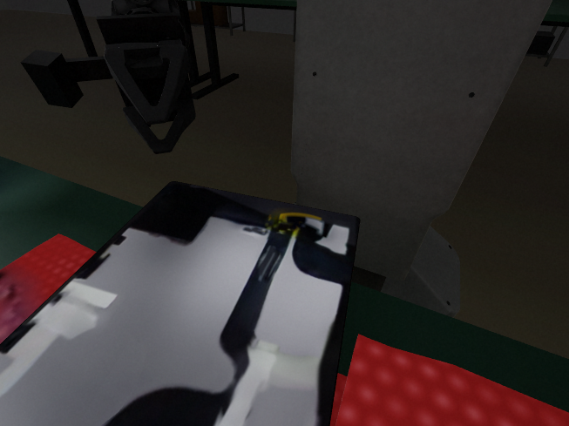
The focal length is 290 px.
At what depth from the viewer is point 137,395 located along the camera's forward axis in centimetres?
12.0

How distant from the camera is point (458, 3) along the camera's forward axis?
21.7 cm

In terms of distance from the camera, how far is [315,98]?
301mm

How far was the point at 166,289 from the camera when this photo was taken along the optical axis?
0.159m

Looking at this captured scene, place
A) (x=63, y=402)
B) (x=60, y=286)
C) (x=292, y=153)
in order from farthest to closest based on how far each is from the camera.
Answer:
(x=292, y=153), (x=60, y=286), (x=63, y=402)

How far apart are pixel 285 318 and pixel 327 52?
0.779 ft

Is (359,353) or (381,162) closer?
(359,353)

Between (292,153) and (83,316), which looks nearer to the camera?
(83,316)

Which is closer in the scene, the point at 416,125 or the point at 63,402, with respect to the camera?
the point at 63,402

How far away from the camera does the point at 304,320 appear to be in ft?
0.484

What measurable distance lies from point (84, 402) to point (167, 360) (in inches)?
1.33

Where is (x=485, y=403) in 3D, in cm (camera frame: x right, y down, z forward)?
(5.0, 4.7, 7.4)

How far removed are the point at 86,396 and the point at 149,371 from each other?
25mm

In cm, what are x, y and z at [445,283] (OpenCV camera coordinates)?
(36.1, 15.9, 67.1)

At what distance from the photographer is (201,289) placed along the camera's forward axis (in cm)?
16.0

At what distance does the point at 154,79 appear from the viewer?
0.296 meters

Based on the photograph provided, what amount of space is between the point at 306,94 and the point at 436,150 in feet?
0.453

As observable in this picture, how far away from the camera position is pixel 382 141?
0.981 ft

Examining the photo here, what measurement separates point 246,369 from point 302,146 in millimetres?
259

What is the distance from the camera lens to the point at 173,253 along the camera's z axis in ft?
0.590

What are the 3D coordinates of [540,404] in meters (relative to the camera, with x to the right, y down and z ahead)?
(0.064, 0.048, 0.076)

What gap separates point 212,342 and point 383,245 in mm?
289

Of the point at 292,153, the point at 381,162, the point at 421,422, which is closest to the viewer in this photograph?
the point at 421,422
